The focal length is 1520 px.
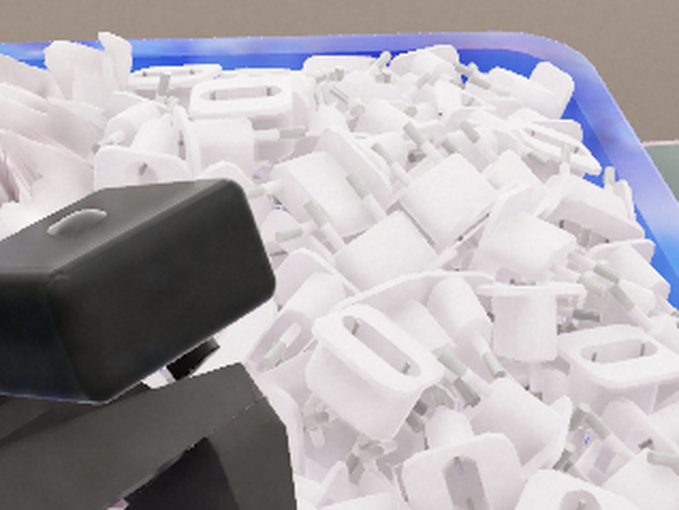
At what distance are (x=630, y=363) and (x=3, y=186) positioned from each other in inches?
8.24

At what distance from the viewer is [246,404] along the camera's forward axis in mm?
321

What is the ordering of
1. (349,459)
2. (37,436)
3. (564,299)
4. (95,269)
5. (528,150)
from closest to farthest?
(95,269) → (37,436) → (349,459) → (564,299) → (528,150)

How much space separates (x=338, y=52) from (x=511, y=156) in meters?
0.136

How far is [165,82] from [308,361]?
0.431ft

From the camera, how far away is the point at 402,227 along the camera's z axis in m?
0.489

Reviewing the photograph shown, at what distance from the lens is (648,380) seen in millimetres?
466

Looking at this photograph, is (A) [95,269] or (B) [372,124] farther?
(B) [372,124]

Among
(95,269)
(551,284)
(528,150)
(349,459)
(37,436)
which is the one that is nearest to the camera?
(95,269)

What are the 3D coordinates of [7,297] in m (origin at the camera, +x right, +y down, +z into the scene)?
(-0.052, 0.007, 0.235)

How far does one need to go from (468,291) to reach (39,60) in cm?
24.6

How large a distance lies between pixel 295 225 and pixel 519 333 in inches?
3.12

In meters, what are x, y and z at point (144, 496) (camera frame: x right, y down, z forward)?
(-0.044, 0.054, 0.341)

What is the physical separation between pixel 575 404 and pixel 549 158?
0.355 feet

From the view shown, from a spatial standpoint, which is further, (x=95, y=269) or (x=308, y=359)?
(x=308, y=359)

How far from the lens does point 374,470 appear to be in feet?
1.439

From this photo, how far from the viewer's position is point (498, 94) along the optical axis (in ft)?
2.073

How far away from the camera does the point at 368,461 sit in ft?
1.407

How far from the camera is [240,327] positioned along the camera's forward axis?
1.498 feet

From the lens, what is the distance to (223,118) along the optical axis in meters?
0.496

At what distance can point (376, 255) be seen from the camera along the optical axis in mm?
482

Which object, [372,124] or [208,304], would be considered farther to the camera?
[372,124]

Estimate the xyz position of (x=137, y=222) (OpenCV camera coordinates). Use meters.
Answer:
(-0.032, -0.005, 0.238)
